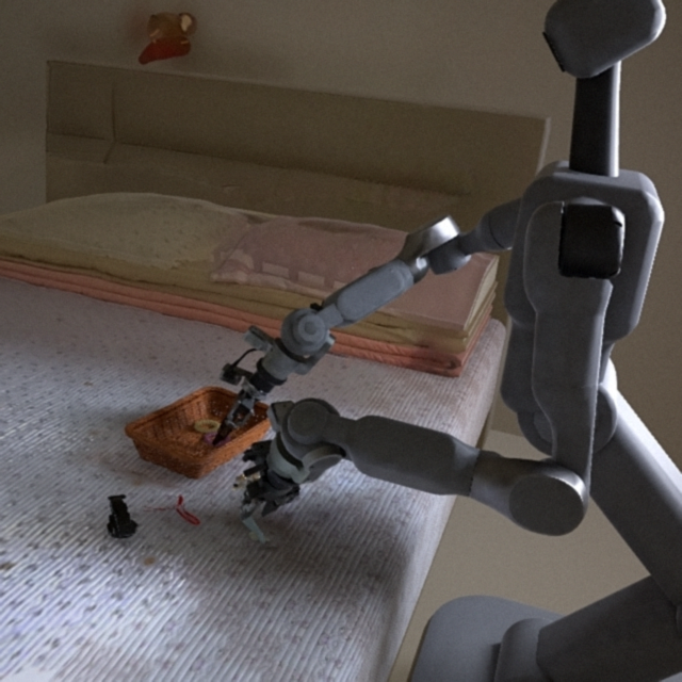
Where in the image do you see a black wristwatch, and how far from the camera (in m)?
(124, 522), 1.363 m

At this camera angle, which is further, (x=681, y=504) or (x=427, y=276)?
(x=427, y=276)

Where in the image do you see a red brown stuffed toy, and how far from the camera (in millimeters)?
[174, 42], 2970 millimeters

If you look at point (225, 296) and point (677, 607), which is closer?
point (677, 607)

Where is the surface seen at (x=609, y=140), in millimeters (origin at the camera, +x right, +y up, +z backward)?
(398, 298, -1222)

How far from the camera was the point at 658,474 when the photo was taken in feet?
4.300

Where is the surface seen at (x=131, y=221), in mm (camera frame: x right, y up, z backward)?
(-648, 371, -2545)

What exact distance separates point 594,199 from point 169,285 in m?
1.570

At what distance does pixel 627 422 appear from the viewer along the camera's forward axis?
1320 mm

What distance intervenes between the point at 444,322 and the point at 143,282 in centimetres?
91.8

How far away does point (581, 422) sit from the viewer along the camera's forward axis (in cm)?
110.5

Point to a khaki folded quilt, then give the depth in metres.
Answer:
(67, 258), 2.520 metres

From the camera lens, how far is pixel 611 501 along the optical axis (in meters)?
1.328

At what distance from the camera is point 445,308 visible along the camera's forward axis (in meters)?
2.256

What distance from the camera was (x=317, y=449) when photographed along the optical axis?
1188 millimetres

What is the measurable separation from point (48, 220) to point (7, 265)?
0.193 meters

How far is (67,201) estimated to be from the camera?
2.687 m

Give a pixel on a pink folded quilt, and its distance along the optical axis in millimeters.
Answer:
[81,281], 2523 millimeters

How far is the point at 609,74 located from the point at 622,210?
0.219 m

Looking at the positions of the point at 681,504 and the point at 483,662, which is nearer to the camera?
the point at 681,504

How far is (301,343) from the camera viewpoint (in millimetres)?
1592
